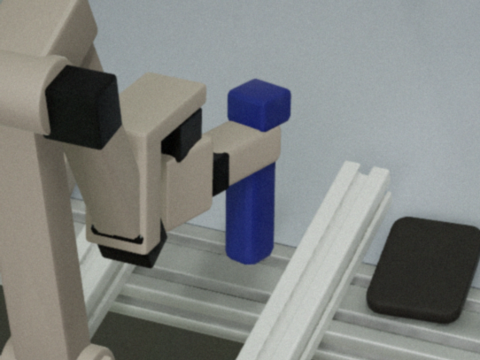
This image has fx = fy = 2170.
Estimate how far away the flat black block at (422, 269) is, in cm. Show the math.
Actual span ~ 5.9 cm
Edge pixels: (380, 255), (470, 285)
Apparent span = sqrt((470 - 380)**2 + (285 - 255)**2) = 95 px
Distance = focal length * actual span / apparent span = 2170 * 5.9 / 95 = 134.8 cm
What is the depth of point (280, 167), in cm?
138.5
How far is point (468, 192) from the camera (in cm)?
135.5
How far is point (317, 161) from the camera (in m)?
1.39
